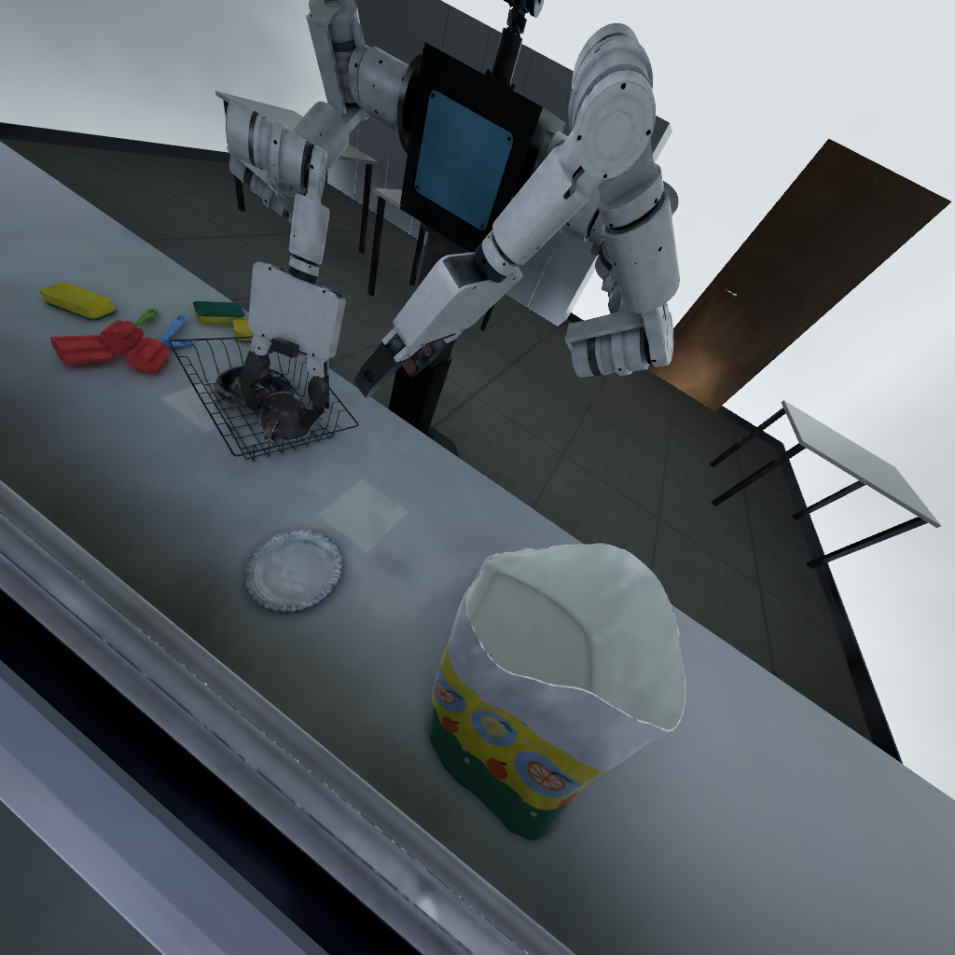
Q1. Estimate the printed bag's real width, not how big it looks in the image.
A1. About 43.6 centimeters, judging by the image.

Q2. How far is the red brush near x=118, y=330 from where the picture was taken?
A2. It's roughly 71.6 centimeters from the lens.

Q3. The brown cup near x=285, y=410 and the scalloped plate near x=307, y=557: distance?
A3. 31.3 centimeters or so.

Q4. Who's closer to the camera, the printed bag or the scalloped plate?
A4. Should be the printed bag.

